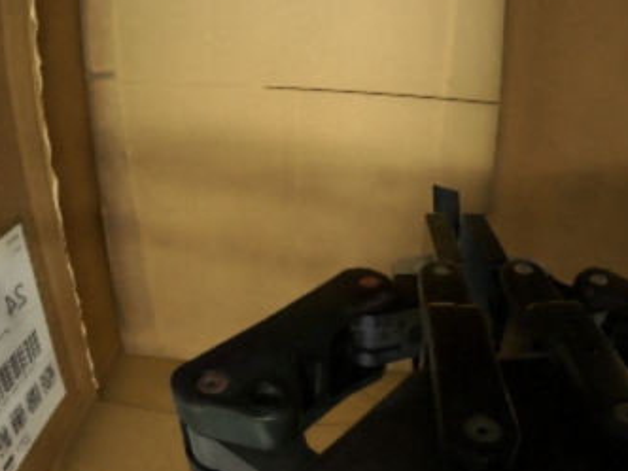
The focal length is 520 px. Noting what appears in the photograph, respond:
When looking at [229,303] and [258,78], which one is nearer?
[258,78]

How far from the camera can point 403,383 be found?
0.301 feet

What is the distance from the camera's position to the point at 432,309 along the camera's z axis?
100 millimetres

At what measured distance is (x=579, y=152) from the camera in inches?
8.64

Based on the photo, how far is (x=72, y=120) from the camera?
15.04 inches

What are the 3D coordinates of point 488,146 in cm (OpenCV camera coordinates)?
(14.2, -7.1, 39.8)

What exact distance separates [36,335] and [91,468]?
0.126 m

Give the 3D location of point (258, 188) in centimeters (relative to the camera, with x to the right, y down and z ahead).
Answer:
(-4.6, -3.9, 42.6)

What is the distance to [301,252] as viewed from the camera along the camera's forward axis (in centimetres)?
44.9

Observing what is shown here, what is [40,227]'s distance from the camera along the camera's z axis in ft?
1.112

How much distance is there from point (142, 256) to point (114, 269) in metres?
0.036

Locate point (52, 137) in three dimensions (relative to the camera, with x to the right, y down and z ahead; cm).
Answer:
(-20.1, -7.0, 35.5)

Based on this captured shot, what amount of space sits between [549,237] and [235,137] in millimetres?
255

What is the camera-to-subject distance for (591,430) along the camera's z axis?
0.071 metres

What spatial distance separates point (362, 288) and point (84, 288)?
367 mm

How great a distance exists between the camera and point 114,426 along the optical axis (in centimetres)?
42.0

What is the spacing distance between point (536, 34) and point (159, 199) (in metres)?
0.324

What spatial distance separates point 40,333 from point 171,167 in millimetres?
173

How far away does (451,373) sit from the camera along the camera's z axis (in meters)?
0.082
